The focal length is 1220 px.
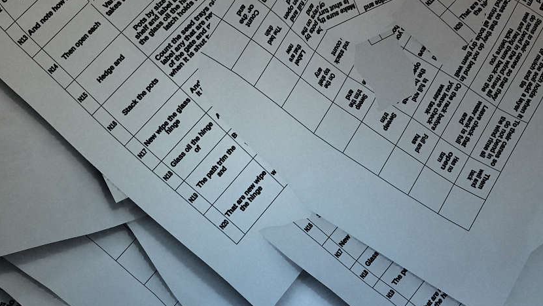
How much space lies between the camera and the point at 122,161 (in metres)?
0.501

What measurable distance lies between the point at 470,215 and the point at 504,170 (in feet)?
0.085

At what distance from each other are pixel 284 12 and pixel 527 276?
155mm

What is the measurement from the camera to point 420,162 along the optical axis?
53.1 cm

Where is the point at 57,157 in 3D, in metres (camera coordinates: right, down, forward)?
(-0.088, 0.002, 0.498)

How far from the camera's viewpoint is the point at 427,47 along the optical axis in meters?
0.540

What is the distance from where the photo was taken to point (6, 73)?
1.616 ft

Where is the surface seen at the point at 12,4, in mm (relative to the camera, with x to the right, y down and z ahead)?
(-106, -61, 496)

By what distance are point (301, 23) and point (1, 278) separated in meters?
0.167

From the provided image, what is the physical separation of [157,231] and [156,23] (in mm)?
87

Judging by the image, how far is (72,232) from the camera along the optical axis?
0.492 meters

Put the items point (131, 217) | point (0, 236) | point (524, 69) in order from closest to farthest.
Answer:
point (0, 236), point (131, 217), point (524, 69)

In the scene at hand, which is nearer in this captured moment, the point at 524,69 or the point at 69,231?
the point at 69,231

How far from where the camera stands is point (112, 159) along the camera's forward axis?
0.500 m

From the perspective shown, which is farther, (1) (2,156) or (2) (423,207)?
(2) (423,207)

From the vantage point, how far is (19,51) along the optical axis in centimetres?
49.6

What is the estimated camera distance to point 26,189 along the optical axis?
486 mm
